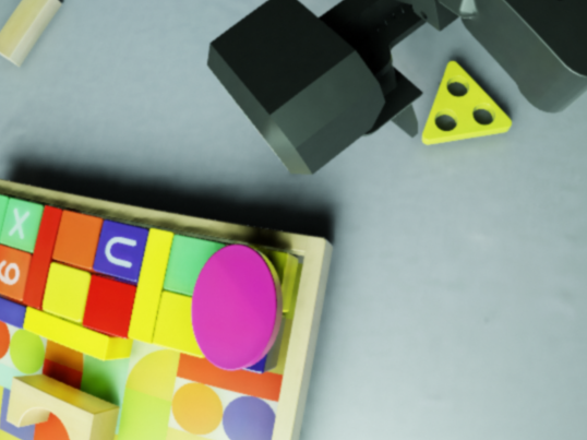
Q: which one closer to camera, the green cube @ (20, 211) or the magenta round block @ (232, 273)?
A: the magenta round block
Q: Please check if the magenta round block @ (232, 273)'s width goes beyond 2.5 cm.
A: yep
Q: Report the point-to-point distance between the long yellow block @ (154, 282) and the yellow triangle @ (460, 131).
A: 18.1 cm
Q: please estimate depth for the long yellow block @ (154, 282)
A: 25.5 cm
